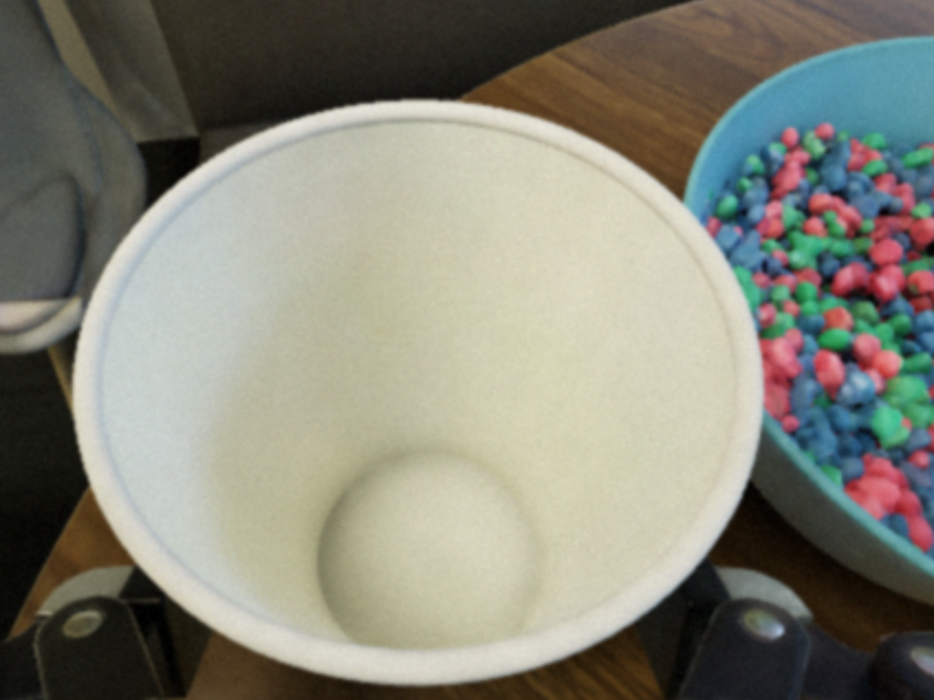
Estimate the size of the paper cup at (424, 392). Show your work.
Real span: about 8.4 cm
Endpoints: (73, 392), (764, 392)
Span in pixels = 764 - 73 = 691 px
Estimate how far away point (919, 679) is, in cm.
8.1
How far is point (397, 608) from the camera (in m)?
0.174
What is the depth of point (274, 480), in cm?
15.0
